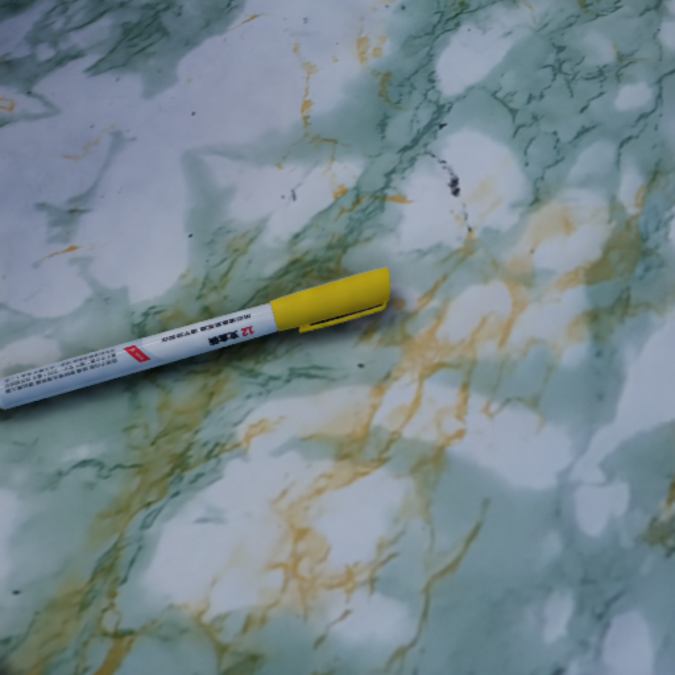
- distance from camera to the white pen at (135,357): 21.3 cm
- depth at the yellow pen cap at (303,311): 21.7 cm
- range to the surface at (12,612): 19.6 cm
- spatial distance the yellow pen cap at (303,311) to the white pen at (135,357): 5.7 cm
